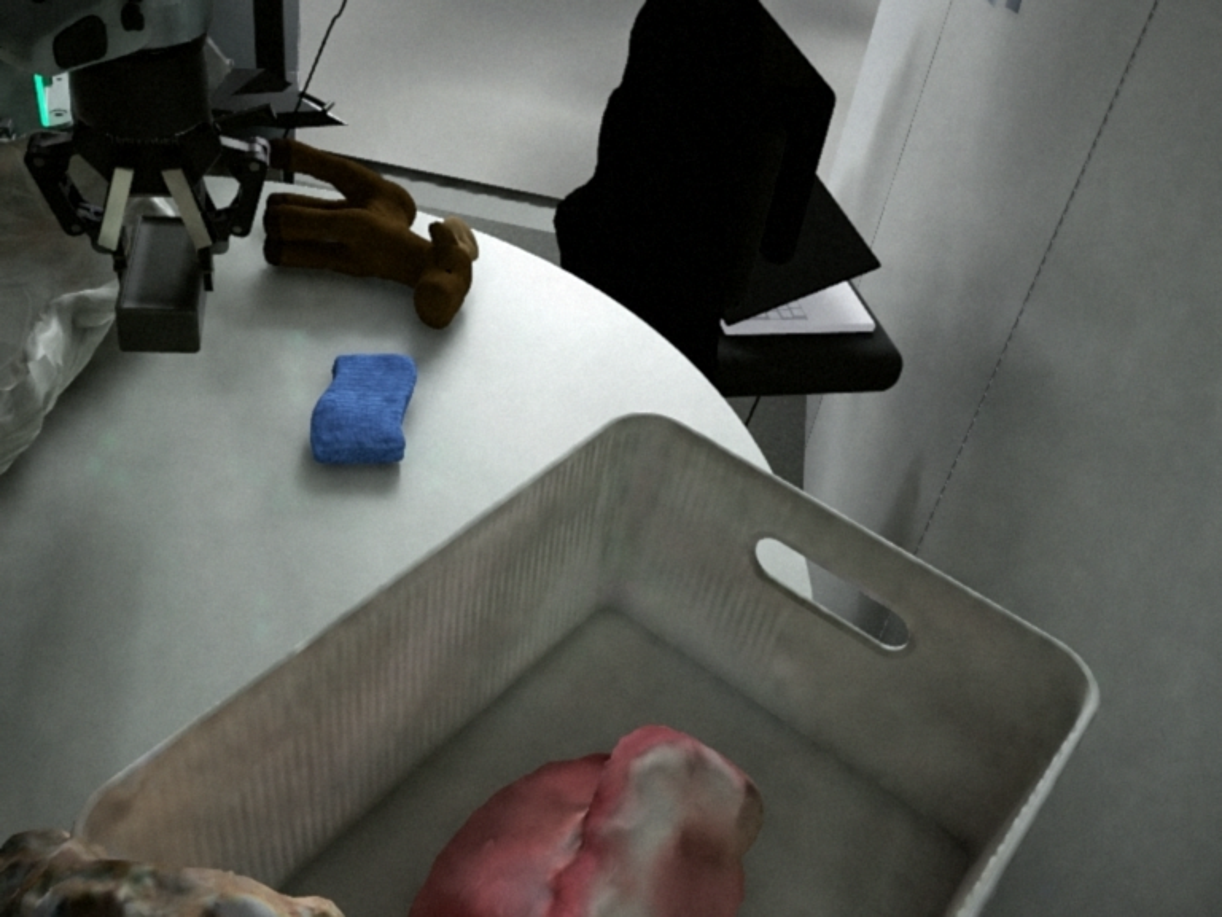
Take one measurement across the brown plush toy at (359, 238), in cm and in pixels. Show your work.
Physical span ≈ 9.3 cm
Edges: (345, 275), (383, 178)
Apparent span = √((383 − 345)² + (275 − 178)²) = 104 px
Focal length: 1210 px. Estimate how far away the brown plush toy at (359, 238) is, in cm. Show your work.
Depth = focal length × physical span / apparent span = 1210 × 9.3 / 104 = 108.2 cm
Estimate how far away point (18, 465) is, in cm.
80.1
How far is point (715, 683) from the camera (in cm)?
73.9
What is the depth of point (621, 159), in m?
1.507
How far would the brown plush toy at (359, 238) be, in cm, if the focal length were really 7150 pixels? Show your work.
Depth = focal length × physical span / apparent span = 7150 × 9.3 / 104 = 639.4 cm
